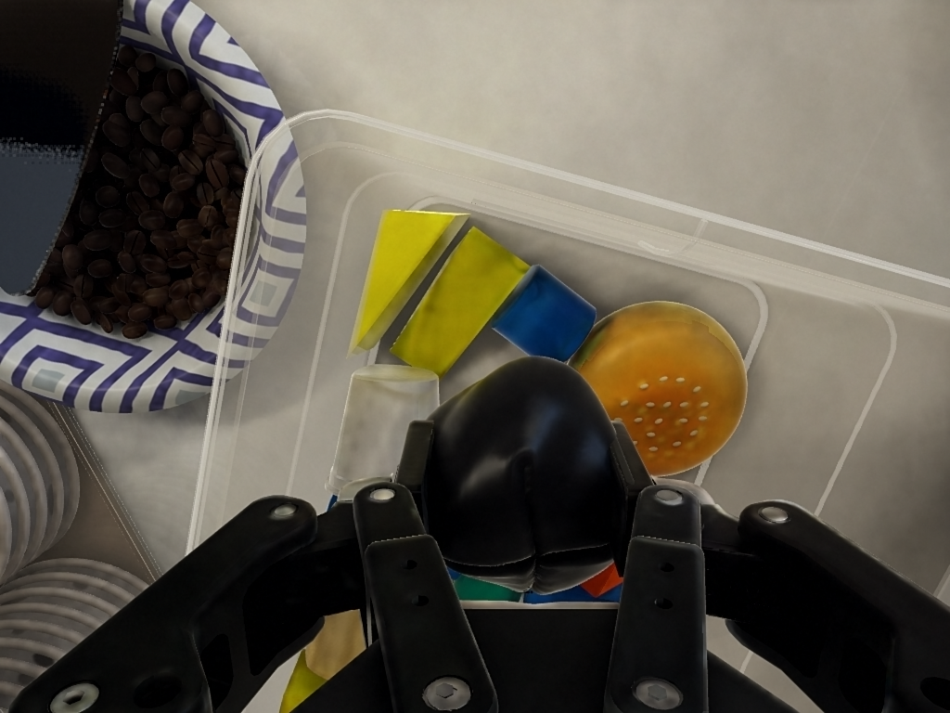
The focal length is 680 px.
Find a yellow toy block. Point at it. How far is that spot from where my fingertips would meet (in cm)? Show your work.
Where the fingertips would meet: at (512, 453), depth ≈ 18.2 cm
Yellow toy block: at (490, 265), depth ≈ 24.0 cm
Ahead = object depth − fingertip depth = 24.0 − 18.2 = 5.8 cm
Right of the fingertips ≈ -0.5 cm
Down from the fingertips ≈ -5.8 cm
Straight-line distance = √(ahead² + right² + down²) = √(5.8² + (-0.5)² + (-5.8)²) = 8.2 cm
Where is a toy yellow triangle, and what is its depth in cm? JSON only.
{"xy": [422, 241], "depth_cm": 23.9}
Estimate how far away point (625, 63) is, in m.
0.249
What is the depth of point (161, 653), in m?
0.094
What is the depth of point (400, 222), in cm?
23.8
